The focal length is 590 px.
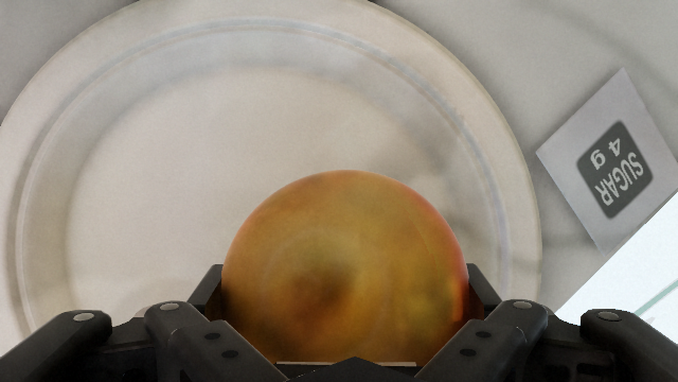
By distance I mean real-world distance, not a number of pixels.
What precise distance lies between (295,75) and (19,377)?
151 mm

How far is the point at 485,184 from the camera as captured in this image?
0.226 meters

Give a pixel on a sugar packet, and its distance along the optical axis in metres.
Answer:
(586,160), 0.232 metres

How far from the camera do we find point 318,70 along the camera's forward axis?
0.228 meters

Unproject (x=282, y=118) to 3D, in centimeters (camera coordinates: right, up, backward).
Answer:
(-2.2, 2.9, -23.3)

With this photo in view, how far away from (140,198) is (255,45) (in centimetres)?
7.9

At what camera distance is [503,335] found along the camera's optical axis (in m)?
0.116

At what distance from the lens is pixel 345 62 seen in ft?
0.723

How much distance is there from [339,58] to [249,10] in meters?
0.037

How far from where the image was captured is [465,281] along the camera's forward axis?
0.164m

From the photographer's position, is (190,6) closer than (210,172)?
Yes

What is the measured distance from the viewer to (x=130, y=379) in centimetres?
13.6

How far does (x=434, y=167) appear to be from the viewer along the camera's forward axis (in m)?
0.237

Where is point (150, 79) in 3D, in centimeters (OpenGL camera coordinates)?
(-7.2, 4.3, -22.5)

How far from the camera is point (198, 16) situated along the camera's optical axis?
0.208 meters

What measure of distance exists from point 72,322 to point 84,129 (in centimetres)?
11.4

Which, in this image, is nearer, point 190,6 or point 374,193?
point 374,193

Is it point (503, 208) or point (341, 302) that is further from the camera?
point (503, 208)
